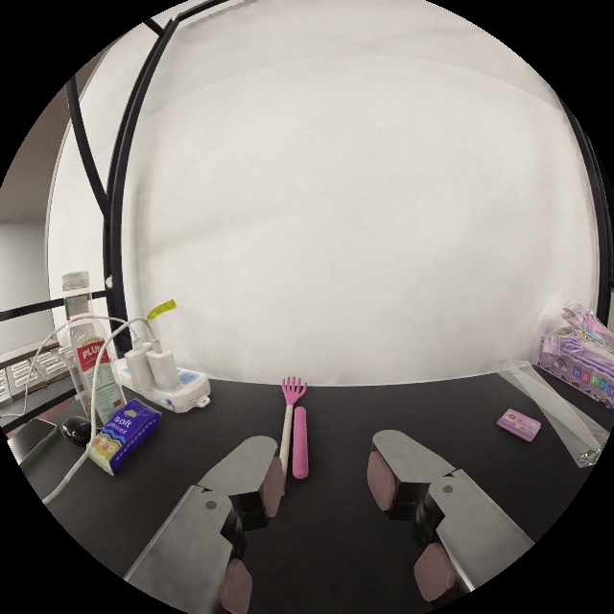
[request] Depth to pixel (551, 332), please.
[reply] 271 millimeters
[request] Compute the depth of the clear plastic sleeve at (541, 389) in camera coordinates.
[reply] 192 millimeters
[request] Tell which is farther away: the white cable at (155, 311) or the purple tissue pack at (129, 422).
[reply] the white cable
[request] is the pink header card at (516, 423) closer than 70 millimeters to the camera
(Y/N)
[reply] N
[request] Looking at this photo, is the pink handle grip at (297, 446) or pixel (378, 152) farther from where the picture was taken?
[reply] pixel (378, 152)
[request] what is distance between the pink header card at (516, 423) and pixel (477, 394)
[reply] 87 millimeters
